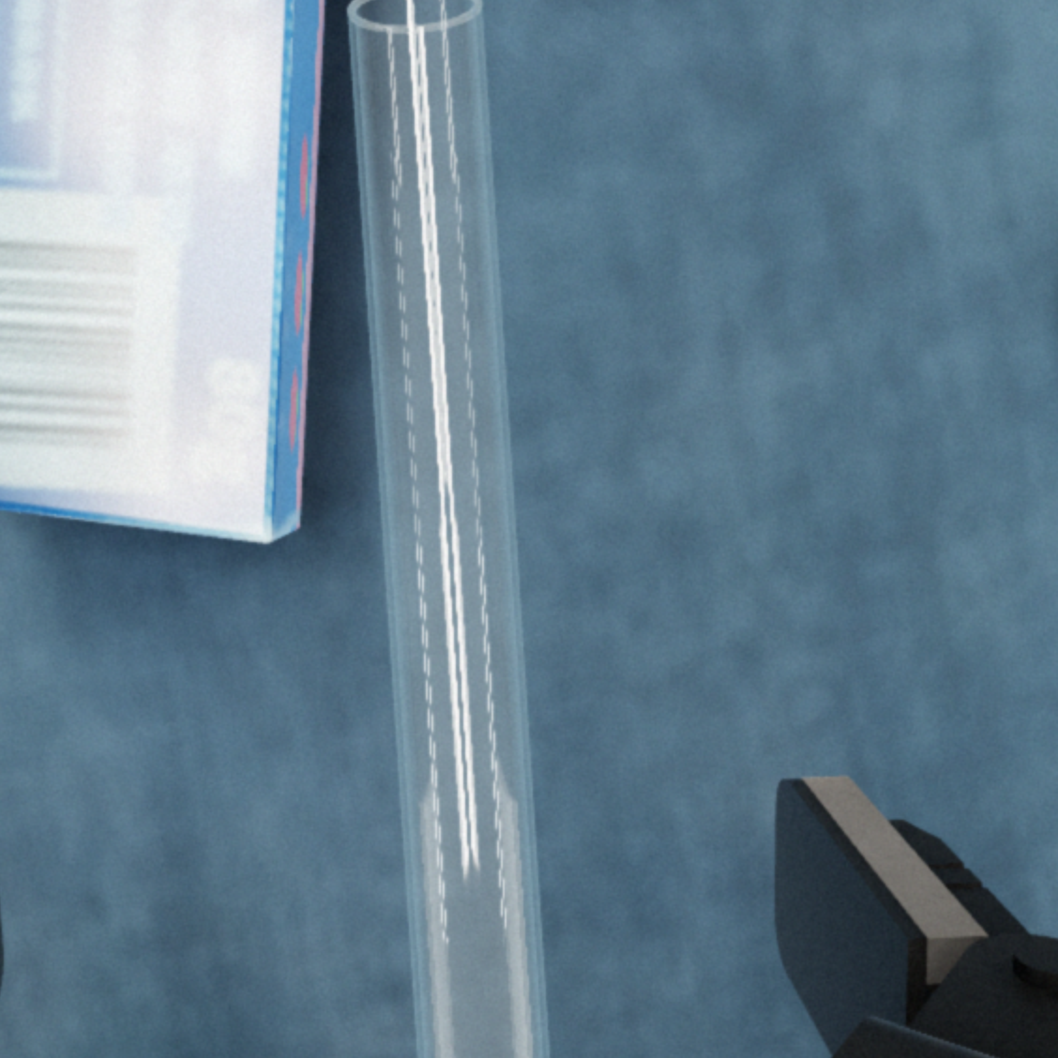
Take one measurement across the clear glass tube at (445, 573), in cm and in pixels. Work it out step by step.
Actual span ≈ 1.9 cm
Edges: (386, 578), (517, 569)
Span in pixels = sqrt((517 - 386)^2 + (578 - 569)^2) = 131 px
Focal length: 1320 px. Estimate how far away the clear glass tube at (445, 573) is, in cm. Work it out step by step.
Distance from the camera = focal length * actual span / span in pixels = 1320 * 1.9 / 131 = 19.1 cm
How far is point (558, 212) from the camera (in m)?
0.208
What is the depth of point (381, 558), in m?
0.209
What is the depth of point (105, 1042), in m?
0.211
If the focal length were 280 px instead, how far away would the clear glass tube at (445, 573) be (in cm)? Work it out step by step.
Distance from the camera = focal length * actual span / span in pixels = 280 * 1.9 / 131 = 4.1 cm
